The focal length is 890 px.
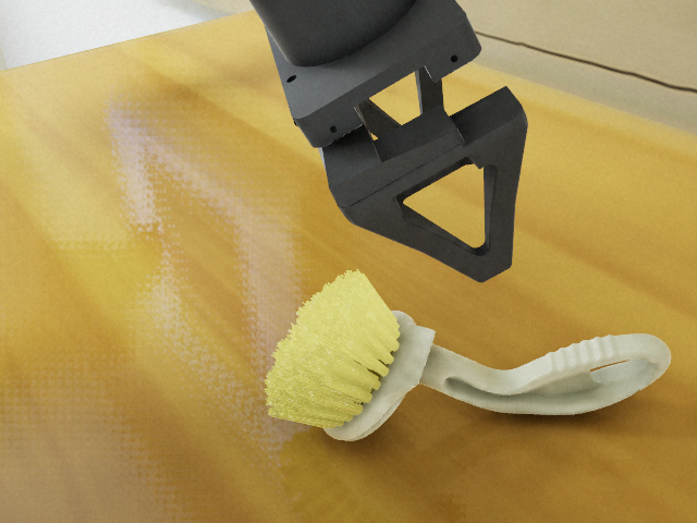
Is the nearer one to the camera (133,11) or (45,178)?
(45,178)

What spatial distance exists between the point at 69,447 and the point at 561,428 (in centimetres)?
23.4

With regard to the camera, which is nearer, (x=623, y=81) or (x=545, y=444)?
(x=545, y=444)

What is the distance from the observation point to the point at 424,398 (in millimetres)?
440

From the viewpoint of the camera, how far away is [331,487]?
39.2 centimetres

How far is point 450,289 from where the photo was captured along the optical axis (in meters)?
0.526

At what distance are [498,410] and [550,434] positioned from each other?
2.6cm

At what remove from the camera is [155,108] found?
861mm

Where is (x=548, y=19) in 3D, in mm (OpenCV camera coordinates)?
(176, -214, 789)

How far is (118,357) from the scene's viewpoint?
0.496 metres

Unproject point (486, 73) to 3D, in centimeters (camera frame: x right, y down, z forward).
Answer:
(13.2, -18.0, 85.9)

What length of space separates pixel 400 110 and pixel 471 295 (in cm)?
31.7

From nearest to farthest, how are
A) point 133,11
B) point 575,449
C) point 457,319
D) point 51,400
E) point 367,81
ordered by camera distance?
1. point 367,81
2. point 575,449
3. point 51,400
4. point 457,319
5. point 133,11

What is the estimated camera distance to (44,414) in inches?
18.00

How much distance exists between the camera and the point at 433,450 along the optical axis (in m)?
0.407

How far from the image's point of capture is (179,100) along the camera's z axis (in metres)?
0.874

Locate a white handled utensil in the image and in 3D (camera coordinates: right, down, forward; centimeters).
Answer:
(475, 384), at (5.8, 5.6, 40.8)

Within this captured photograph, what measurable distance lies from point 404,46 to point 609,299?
0.863ft
